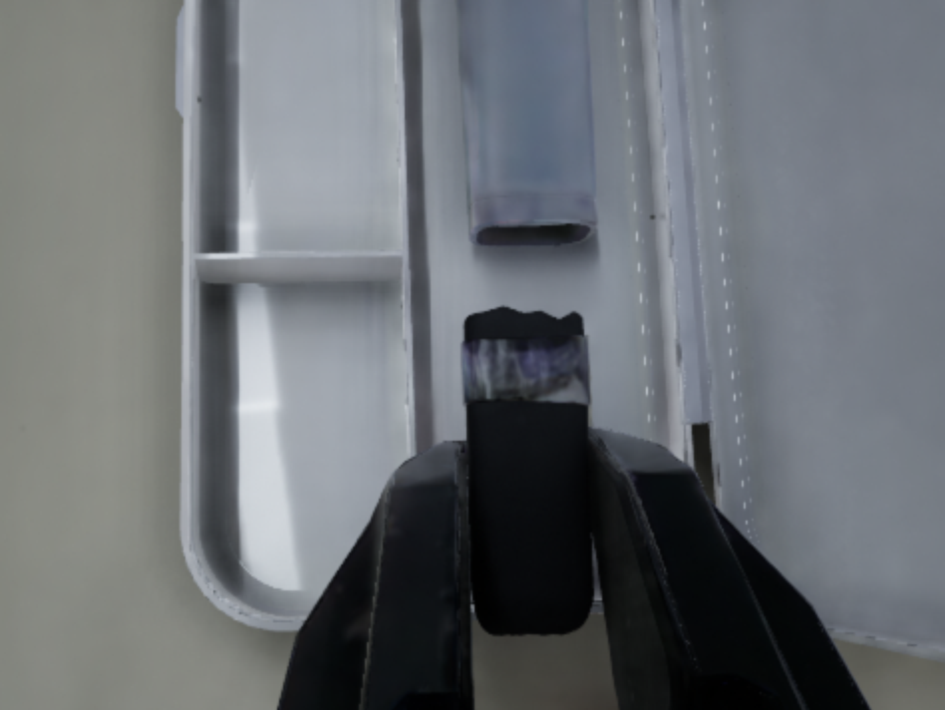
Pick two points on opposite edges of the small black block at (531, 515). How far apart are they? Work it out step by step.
Actual size ≈ 3.9 cm
Edges: (523, 313), (537, 634)
Size in the image = √((537 − 523)² + (634 − 313)²) = 321 px
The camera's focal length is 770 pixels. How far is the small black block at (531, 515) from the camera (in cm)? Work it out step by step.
Depth = focal length × actual size / size in the image = 770 × 3.9 / 321 = 9.4 cm
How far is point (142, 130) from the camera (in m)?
0.15
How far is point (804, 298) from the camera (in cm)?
12.5
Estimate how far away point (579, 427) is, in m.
0.10
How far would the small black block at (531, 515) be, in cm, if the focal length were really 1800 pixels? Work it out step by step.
Depth = focal length × actual size / size in the image = 1800 × 3.9 / 321 = 21.9 cm
